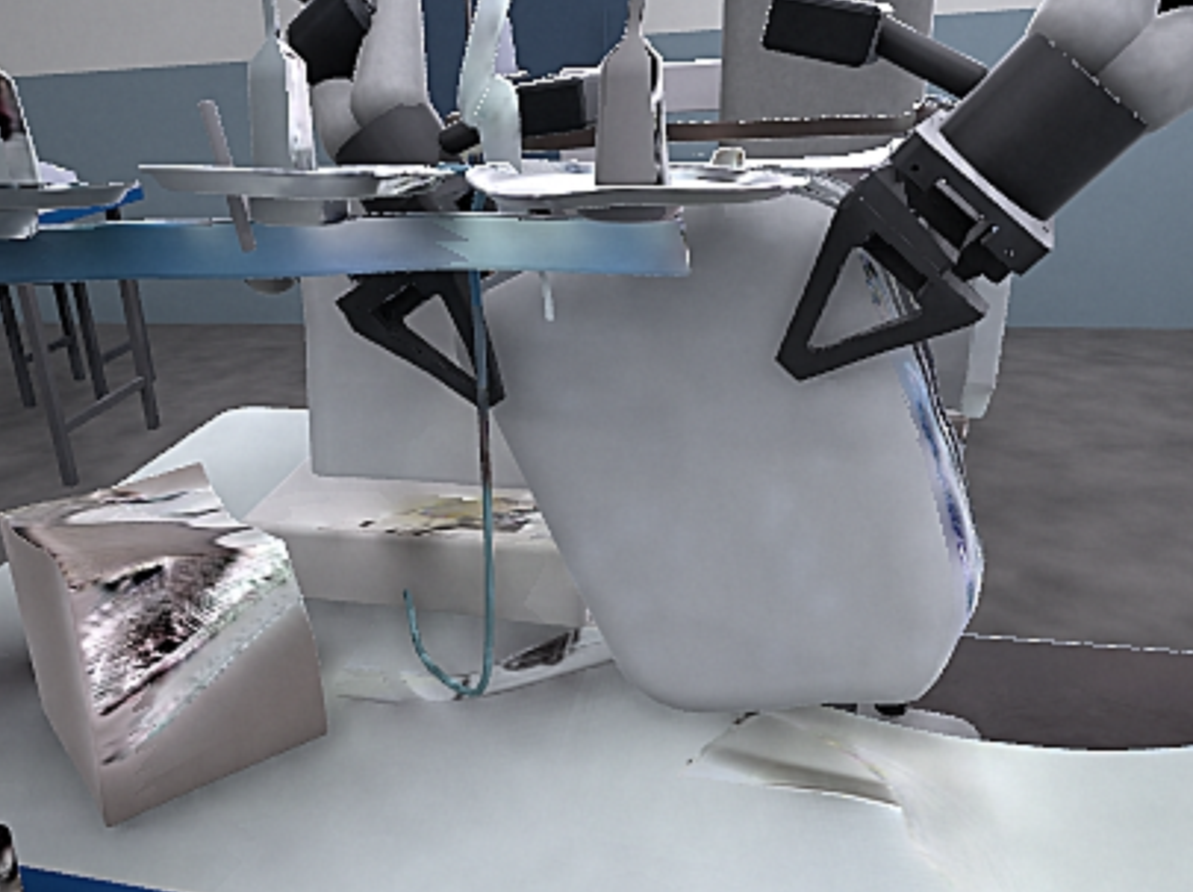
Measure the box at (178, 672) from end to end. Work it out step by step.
Real span ≈ 16.2 cm
Endpoints: (130, 483), (206, 782)
Apparent span = √((206 − 130)² + (782 − 483)²) = 309 px
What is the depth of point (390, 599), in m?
0.647
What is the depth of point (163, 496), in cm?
54.2
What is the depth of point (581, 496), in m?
0.511
